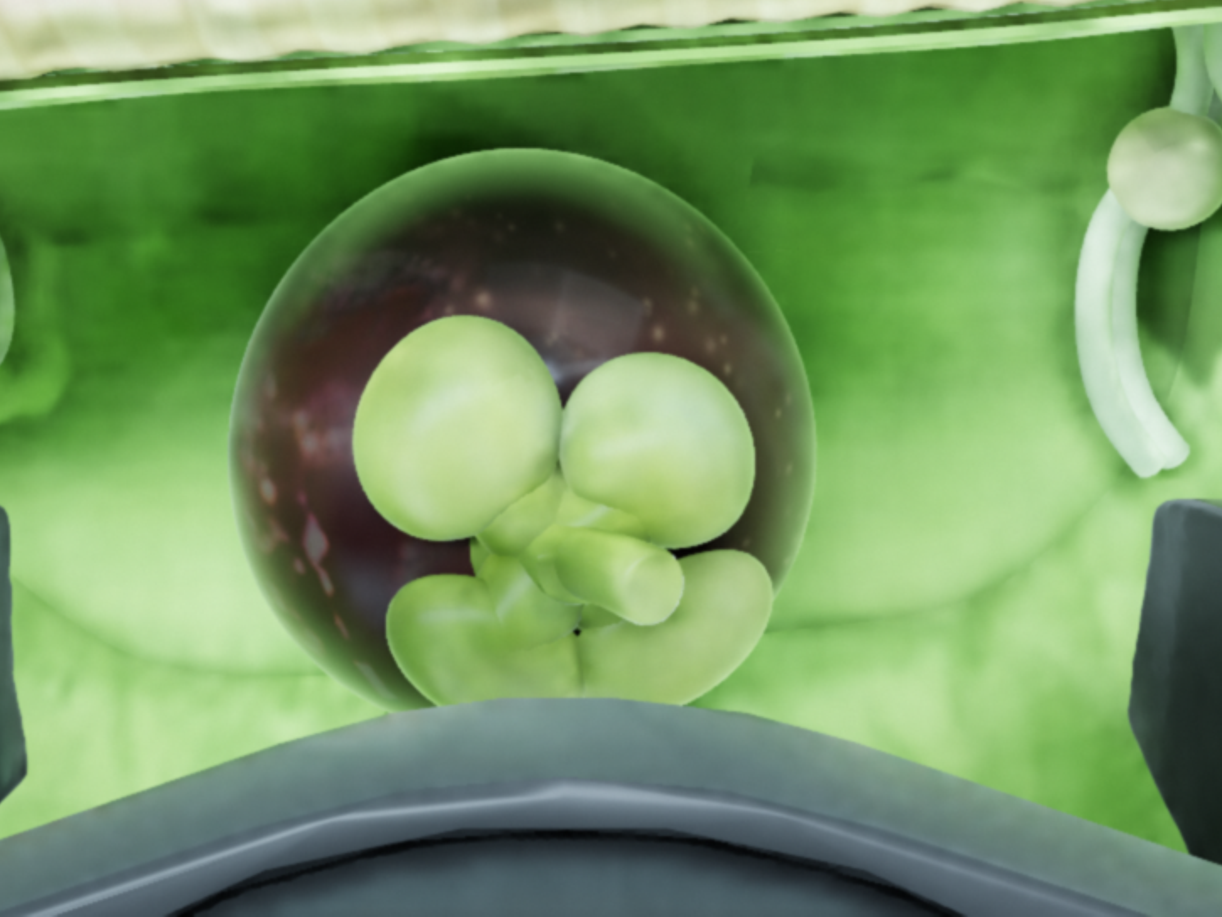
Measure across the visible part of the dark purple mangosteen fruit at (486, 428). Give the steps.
Actual size ≈ 6.1 cm
Edge pixels: (227, 435), (815, 421)
Size in the image = sqrt((815 - 227)^2 + (435 - 421)^2) = 588 px
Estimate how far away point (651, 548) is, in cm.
16.8
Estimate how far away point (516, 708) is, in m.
0.067
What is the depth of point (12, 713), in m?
0.153
